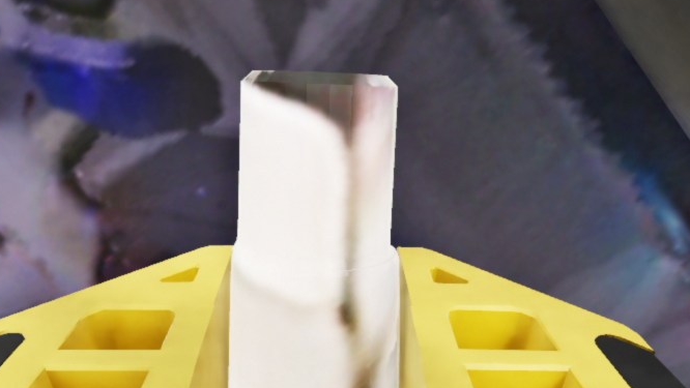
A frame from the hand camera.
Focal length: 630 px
**depth of the spot at 93,320
[A] 5.3 cm
[B] 7.5 cm**
B

**Need depth of the spot at 377,190 from the camera.
[A] 4.3 cm
[B] 8.4 cm**
B

**What's the distance to the spot at 552,124 from the camera position?
[A] 10.4 cm
[B] 17.9 cm
[C] 30.8 cm
[D] 53.0 cm**
A

**Would you say the spot at 137,162 lies more than 20 cm from where the camera is?
[A] No
[B] Yes**
A

